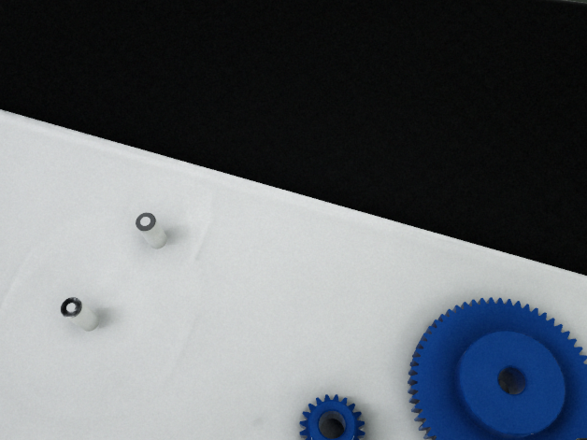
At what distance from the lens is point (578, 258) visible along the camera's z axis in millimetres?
241

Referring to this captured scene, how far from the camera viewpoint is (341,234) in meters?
0.244

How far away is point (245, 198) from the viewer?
0.253 meters

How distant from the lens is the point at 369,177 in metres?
0.261

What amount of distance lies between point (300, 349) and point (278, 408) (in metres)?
0.022

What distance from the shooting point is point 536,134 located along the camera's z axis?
0.871ft

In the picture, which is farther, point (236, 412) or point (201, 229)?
point (201, 229)

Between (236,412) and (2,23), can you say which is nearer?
(236,412)

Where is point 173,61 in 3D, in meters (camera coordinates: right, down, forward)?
(-0.058, -0.077, 0.294)

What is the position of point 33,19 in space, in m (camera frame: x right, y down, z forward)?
(-0.134, -0.104, 0.311)

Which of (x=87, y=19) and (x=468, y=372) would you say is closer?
(x=468, y=372)

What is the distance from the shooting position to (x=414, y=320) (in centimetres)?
22.7

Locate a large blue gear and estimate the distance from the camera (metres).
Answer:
(440, 390), 0.206 metres

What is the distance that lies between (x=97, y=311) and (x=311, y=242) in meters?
0.087

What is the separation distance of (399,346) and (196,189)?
0.343 feet

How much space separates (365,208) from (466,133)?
59 millimetres

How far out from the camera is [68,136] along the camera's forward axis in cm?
27.1

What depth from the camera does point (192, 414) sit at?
21.8 cm
